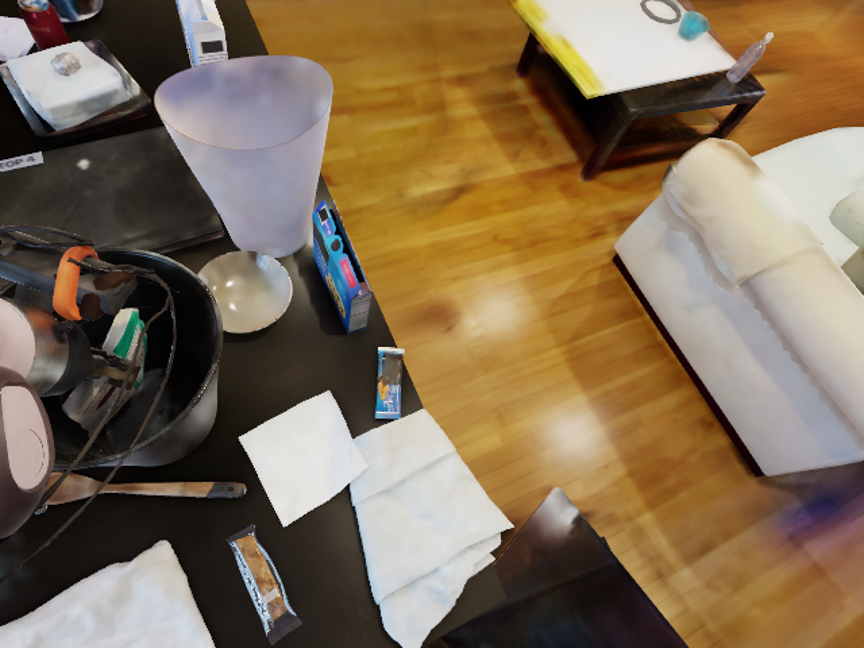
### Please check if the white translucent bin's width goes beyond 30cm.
No

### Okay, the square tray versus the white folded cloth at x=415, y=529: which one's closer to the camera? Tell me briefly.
The white folded cloth, I think.

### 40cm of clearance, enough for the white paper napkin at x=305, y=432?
Yes

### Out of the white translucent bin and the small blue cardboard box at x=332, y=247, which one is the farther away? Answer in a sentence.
The small blue cardboard box, it's more distant.

